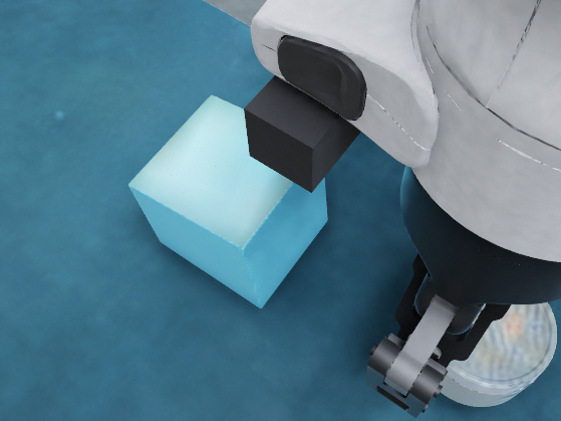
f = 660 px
Q1. Is it the case that the round jar near (472, 400) is closer to the camera than pixel (309, 334)?
A) No
B) Yes
A1. B)

Q2. Is it the case that the light blue cube near (253, 208) is closer to the camera than pixel (461, 359)?
A) Yes
B) No
A2. B)

Q3. Is it the case that pixel (30, 81) is closer to the camera than pixel (20, 312)?
A) No
B) Yes
A3. A)

Q4. Please report the distance between the lens and pixel (248, 378).
A) 9.6 cm
B) 18.3 cm
C) 5.1 cm
D) 34.7 cm
A4. D)

Q5. What's the depth to pixel (300, 308)?
A) 53.6 cm
B) 36.5 cm
A5. B)

Q6. From where this photo was taken, how far away is pixel (223, 358)?
A) 21.0 cm
B) 35.2 cm
A6. B)

